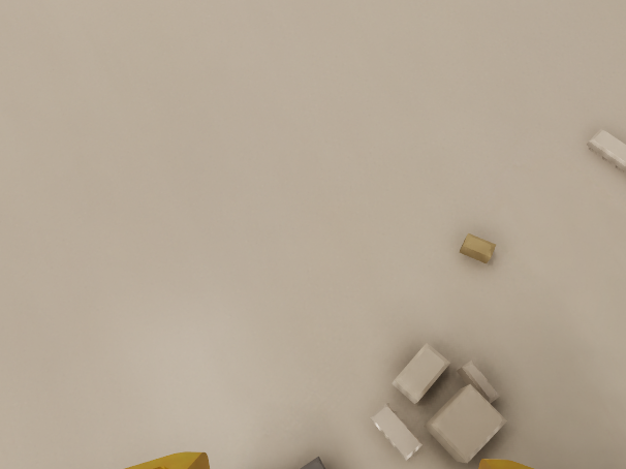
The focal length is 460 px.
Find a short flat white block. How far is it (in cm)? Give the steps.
Location: (386, 413)
Edges: (377, 410), (414, 452)
Size in pixels = √((414 − 377)² + (452 − 410)²) = 56 px
Real size ≈ 1.8 cm
Distance = focal length × real size ÷ size in pixels = 460 × 1.8 ÷ 56 = 14.8 cm
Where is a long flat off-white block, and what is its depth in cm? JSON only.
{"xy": [620, 158], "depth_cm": 18.5}
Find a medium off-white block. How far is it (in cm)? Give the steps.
Location: (426, 363)
Edges: (403, 393), (438, 352)
Size in pixels = √((438 − 403)² + (393 − 352)²) = 54 px
Real size ≈ 1.8 cm
Distance = focal length × real size ÷ size in pixels = 460 × 1.8 ÷ 54 = 15.3 cm
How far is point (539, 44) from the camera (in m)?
0.210
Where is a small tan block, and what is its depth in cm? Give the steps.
Location: (481, 252)
Edges: (463, 242), (492, 254)
Size in pixels = √((492 − 463)² + (254 − 242)²) = 31 px
Real size ≈ 1.1 cm
Distance = focal length × real size ÷ size in pixels = 460 × 1.1 ÷ 31 = 16.3 cm
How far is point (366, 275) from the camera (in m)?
0.177
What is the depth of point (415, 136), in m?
0.196
